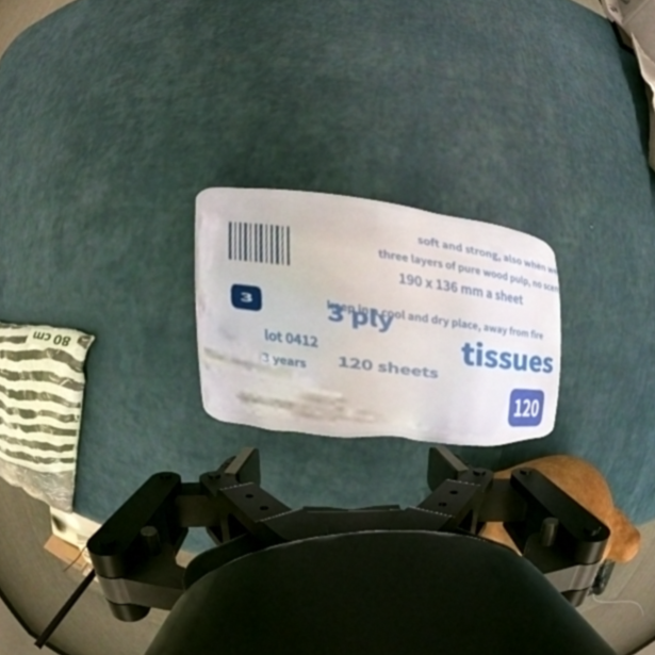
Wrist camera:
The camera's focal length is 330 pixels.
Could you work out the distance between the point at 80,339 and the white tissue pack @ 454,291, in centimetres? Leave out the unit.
30.3
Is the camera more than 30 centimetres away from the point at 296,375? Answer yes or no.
no
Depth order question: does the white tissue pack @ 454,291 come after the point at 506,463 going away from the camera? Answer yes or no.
no
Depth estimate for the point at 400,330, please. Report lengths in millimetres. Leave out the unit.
157
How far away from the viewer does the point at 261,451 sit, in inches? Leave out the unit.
10.3
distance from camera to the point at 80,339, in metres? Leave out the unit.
0.245
